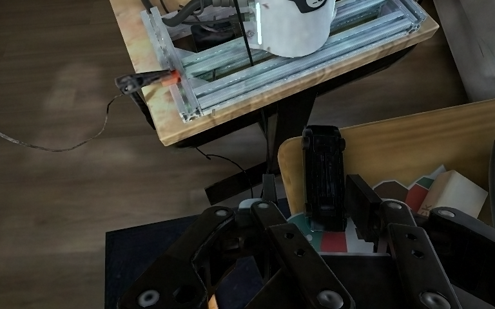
* **lateral and vertical end effector move to the spot at 484,142:** 0.128 m to the right; 0.020 m up
* **the spot at 306,27 separation from fingertips:** 0.366 m
* **lateral correction for the spot at 258,105:** left
* **forward gap from the fingertips along the gripper's pointing direction to the spot at 484,142:** 0.038 m
* **the spot at 258,105 along-axis distance ahead of gripper:** 0.382 m
